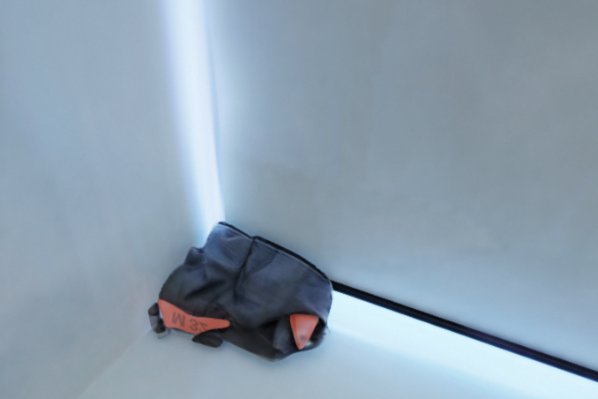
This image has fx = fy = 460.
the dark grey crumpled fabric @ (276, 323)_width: 24.2 cm
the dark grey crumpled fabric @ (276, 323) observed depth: 66.5 cm
